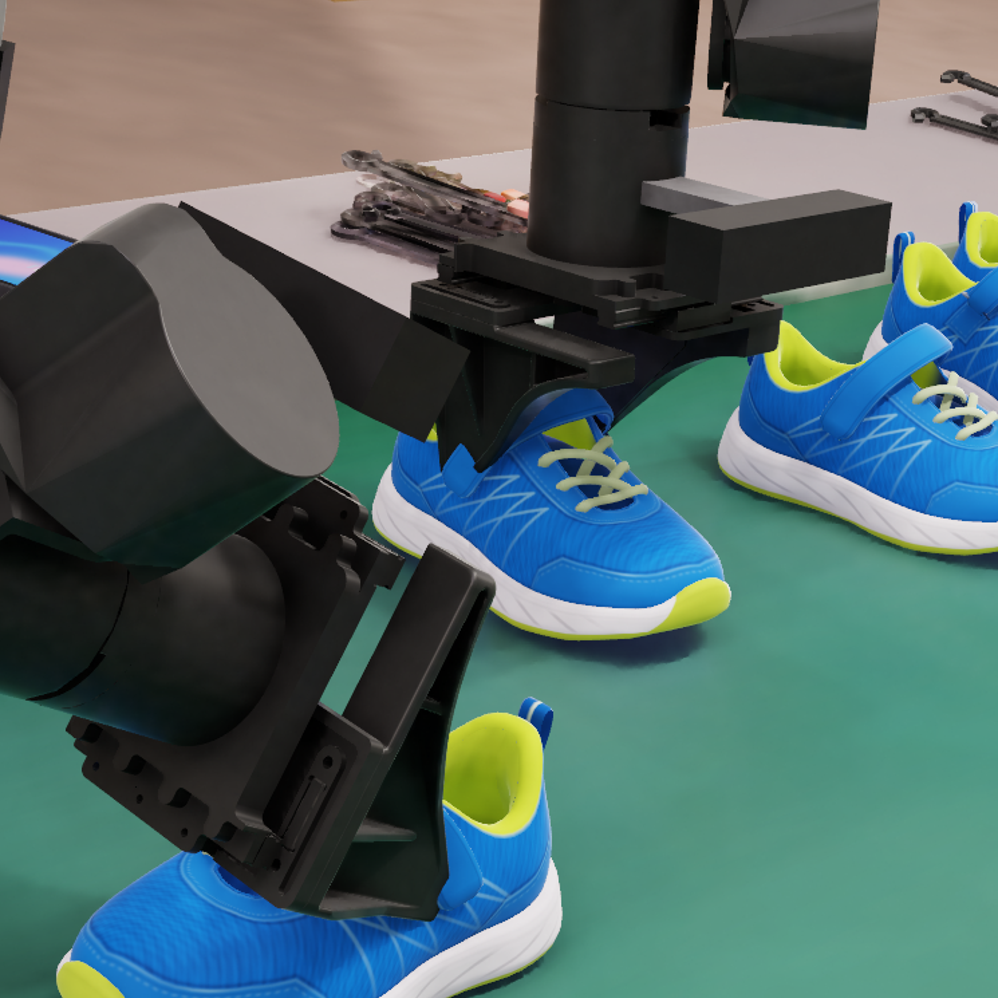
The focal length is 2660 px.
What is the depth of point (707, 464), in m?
1.205
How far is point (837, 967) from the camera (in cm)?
83.1
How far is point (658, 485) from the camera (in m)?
1.174
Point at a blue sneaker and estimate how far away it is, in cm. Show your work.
Position in the image: (895, 417)
Edge pixels: (879, 537), (952, 344)
Apparent span = √((952 - 879)² + (537 - 344)²) = 206 px
Real span ≈ 9.3 cm
Depth = focal length · real span / apparent span = 2660 · 9.3 / 206 = 120.1 cm
